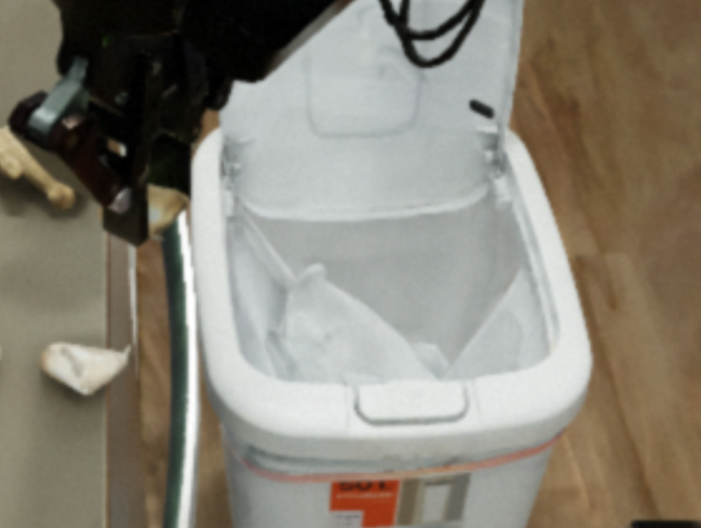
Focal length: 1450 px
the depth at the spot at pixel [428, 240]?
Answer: 149cm.
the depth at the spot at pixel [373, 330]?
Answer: 140cm.
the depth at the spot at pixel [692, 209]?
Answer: 218cm.
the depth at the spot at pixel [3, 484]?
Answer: 64cm.
